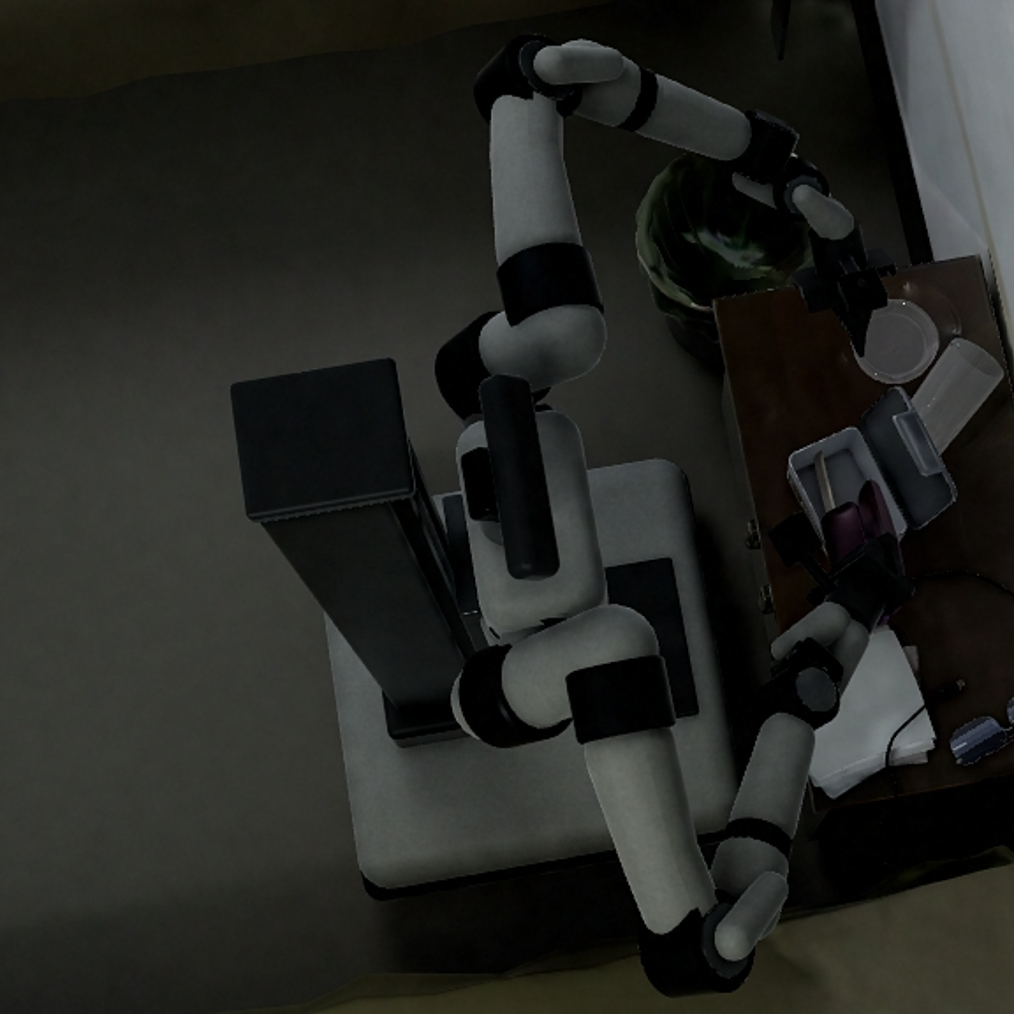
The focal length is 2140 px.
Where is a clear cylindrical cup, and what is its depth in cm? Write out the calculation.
Position in the image: (951, 409)
Edge pixels: (928, 375), (975, 412)
Span in the image = √((975 - 928)² + (412 - 375)²) = 60 px
True span ≈ 6.7 cm
Depth = focal length × true span / span in the image = 2140 × 6.7 / 60 = 239.0 cm
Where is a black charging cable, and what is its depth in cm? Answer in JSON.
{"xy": [947, 689], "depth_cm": 234.9}
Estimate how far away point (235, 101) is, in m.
3.01
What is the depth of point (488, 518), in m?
1.81
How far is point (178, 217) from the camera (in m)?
2.96
